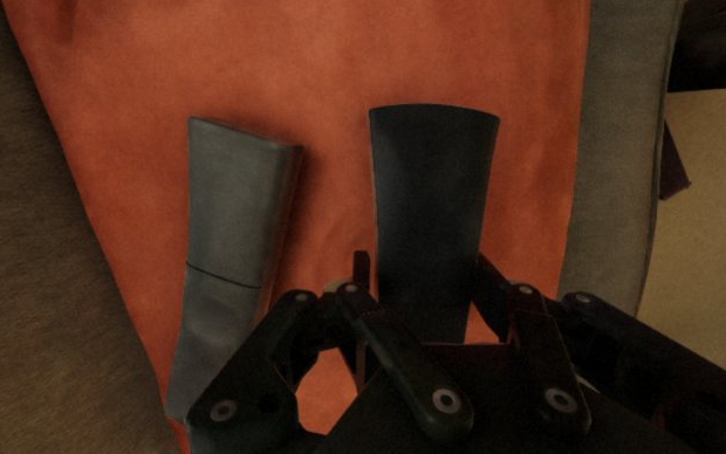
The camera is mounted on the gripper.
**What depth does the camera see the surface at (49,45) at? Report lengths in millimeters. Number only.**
169

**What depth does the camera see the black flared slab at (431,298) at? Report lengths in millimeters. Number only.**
146

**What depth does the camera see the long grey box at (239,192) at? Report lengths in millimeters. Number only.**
146

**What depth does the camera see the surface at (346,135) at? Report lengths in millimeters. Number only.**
158

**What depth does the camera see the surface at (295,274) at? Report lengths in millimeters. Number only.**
187

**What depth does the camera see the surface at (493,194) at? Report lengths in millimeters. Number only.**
189

